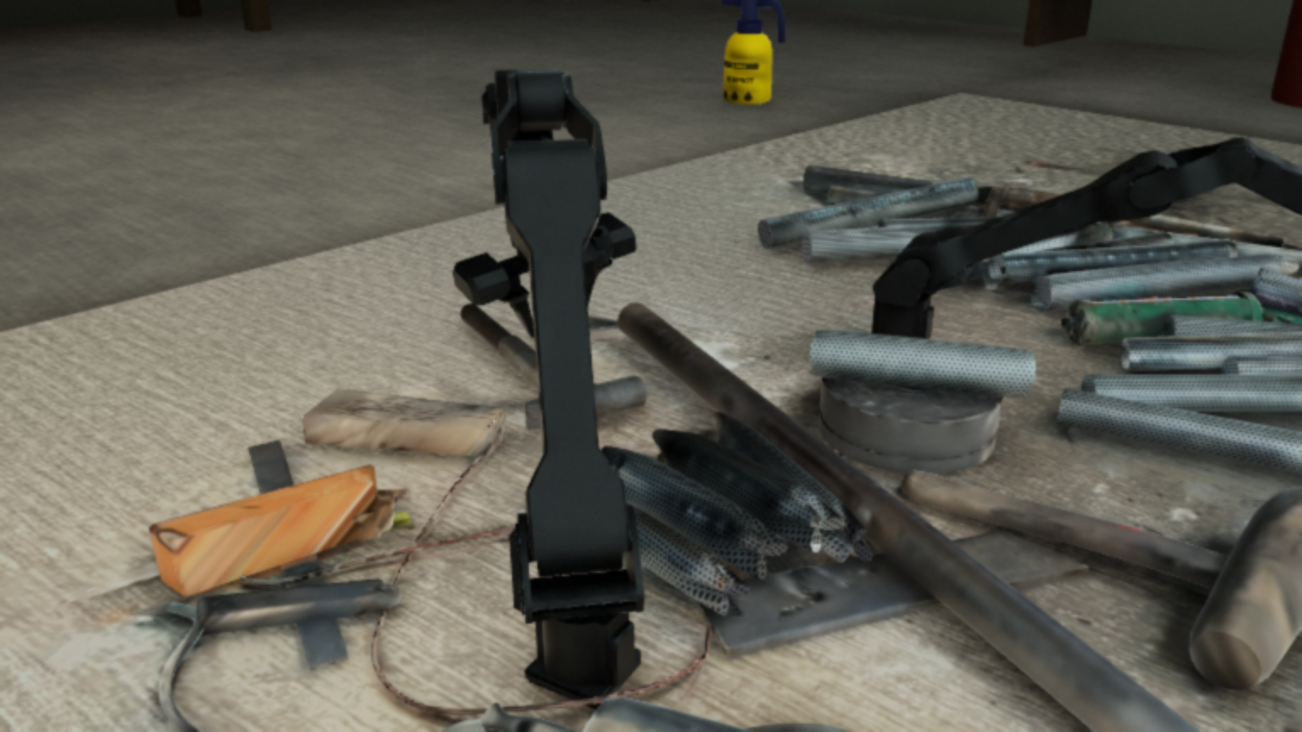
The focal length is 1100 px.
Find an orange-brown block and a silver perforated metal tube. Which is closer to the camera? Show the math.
Orange-brown block: pixel (277, 515), depth ≈ 91.9 cm
Silver perforated metal tube: pixel (926, 365), depth ≈ 109.9 cm
Compare the depths: 91.9 < 109.9
Closer to the camera: orange-brown block
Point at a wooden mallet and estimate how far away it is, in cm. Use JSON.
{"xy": [1265, 568], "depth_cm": 82.6}
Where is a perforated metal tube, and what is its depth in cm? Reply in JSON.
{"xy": [795, 524], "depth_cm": 90.8}
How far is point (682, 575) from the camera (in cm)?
87.4
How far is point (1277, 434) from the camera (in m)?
1.080
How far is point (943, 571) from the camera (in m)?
0.861
